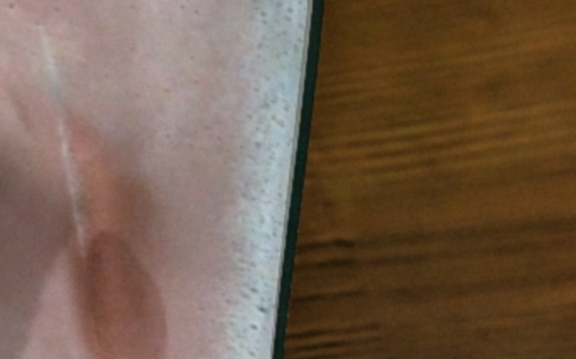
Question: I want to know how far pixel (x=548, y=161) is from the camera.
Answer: Around 24.5 cm.

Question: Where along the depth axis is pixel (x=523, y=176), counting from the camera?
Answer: Roughly 24.7 cm.

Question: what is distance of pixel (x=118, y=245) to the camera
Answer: About 24.6 cm from the camera.

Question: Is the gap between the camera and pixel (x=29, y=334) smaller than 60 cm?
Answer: yes

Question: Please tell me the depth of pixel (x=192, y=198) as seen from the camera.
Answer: Roughly 23.8 cm.

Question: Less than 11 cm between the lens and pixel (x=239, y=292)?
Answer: no

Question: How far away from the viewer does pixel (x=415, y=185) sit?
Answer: 25.2 cm.

